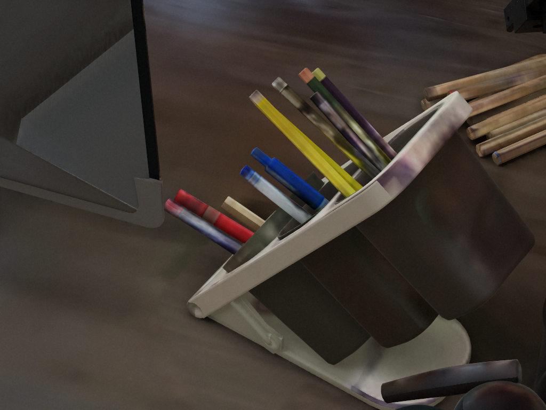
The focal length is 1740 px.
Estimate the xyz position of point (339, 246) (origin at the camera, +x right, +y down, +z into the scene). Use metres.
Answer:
(0.040, 0.025, 1.044)

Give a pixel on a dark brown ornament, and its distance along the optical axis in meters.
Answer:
(486,380), 0.913 meters

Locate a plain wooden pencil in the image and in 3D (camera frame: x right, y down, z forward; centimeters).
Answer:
(499, 155), at (16.5, -3.6, 126.1)

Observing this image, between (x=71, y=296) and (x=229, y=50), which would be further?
(x=229, y=50)

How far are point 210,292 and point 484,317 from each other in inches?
7.35

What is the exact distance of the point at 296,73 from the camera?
1.333 m

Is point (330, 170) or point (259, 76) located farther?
point (259, 76)

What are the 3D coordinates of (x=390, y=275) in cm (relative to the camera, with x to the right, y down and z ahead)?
(7.1, 4.3, 105.3)

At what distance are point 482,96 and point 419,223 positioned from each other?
33.3 centimetres

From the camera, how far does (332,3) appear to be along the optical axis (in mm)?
1395

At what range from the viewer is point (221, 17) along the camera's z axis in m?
1.379

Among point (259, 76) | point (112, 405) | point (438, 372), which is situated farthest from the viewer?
point (259, 76)

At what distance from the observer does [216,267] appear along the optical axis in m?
1.189

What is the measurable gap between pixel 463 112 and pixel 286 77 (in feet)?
1.090

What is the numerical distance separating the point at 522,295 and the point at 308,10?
1.091 ft

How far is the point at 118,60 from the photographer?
3.285 ft

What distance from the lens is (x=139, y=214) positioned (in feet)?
3.651

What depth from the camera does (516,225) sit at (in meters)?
1.034

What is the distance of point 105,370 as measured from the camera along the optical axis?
3.683 ft
